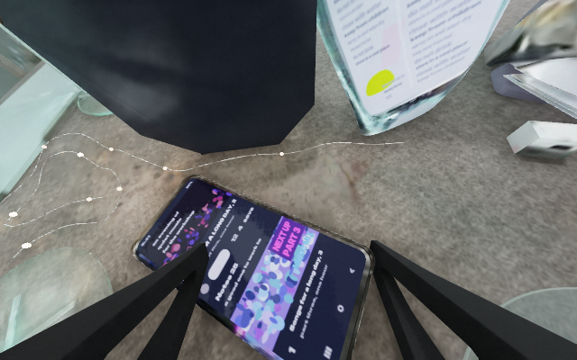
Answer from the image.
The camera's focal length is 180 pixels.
Say the depth of point (31,29).
Answer: 3.2 inches
Tell me which of point (185,225) and point (485,55) sits nearer to the lens.
Answer: point (185,225)
Camera distance of the small white box located at (560,143)?
Answer: 4.5 inches
